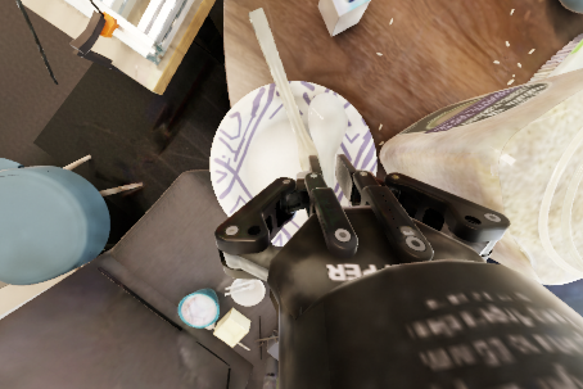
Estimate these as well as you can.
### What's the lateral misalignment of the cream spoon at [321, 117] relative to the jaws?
left by 0.5 cm

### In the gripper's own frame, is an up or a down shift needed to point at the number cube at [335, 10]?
up

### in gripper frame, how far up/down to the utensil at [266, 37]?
up by 9.1 cm

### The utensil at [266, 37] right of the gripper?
no

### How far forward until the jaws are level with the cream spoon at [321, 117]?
0.6 cm

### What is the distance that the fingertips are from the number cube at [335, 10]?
12.6 cm

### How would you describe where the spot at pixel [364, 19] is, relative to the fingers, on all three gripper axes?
right by 4.5 cm / up by 11.4 cm / forward by 8.4 cm

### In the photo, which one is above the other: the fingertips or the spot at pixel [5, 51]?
the spot at pixel [5, 51]

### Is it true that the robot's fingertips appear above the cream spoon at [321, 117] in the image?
no

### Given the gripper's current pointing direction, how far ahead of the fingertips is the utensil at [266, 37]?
1.6 cm

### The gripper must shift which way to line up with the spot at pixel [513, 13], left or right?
right

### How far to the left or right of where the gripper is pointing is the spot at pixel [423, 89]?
right by 11.0 cm

